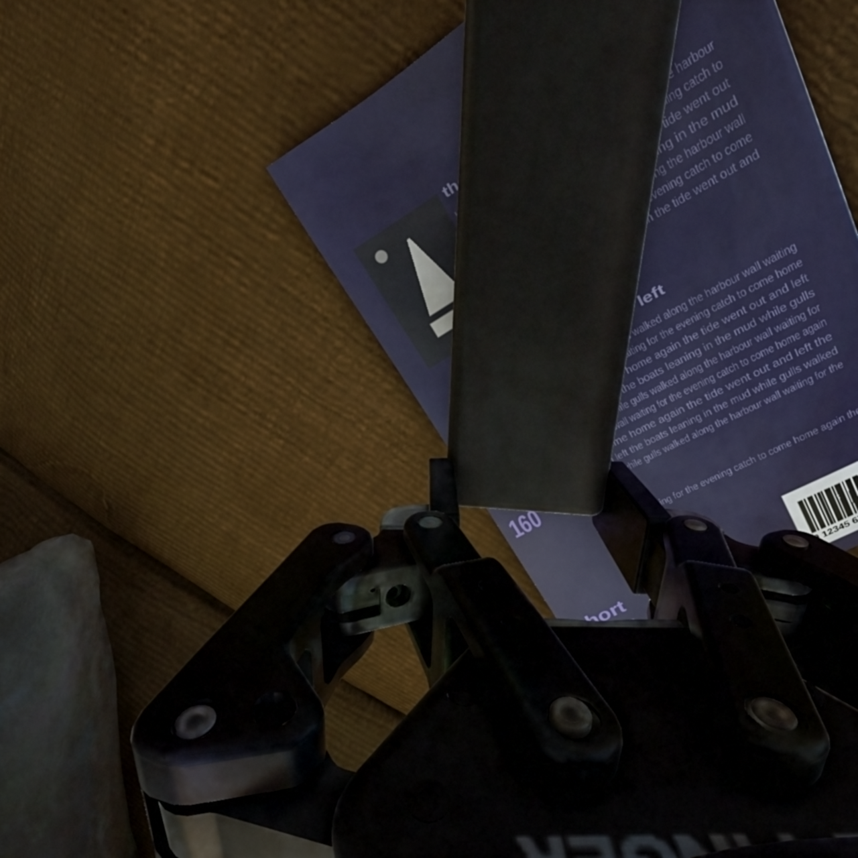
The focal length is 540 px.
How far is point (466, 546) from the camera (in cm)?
11.0
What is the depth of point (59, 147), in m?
0.226
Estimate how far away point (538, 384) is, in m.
0.148
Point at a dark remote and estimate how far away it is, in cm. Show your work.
Location: (535, 123)
Edge pixels: (455, 250), (642, 258)
Apparent size = sqrt((642 - 455)^2 + (258 - 250)^2) = 187 px
Actual size: about 4.6 cm
Depth = focal length * actual size / apparent size = 540 * 4.6 / 187 = 13.3 cm
